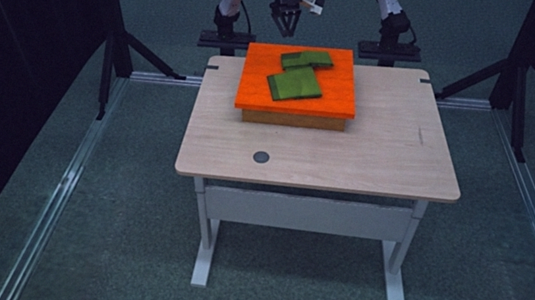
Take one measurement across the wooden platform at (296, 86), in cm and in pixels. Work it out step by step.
True size ≈ 36.0 cm
Edges: (239, 82), (354, 91)
Size in pixels = √((354 - 239)² + (91 - 82)²) = 115 px
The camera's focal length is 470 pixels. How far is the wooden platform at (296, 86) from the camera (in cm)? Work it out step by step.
Depth = focal length × true size / size in pixels = 470 × 36.0 / 115 = 147.1 cm
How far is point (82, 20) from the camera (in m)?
2.845
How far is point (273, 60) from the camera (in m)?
1.583
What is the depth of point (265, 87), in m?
1.474
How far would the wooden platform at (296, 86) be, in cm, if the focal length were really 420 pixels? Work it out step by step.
Depth = focal length × true size / size in pixels = 420 × 36.0 / 115 = 131.5 cm
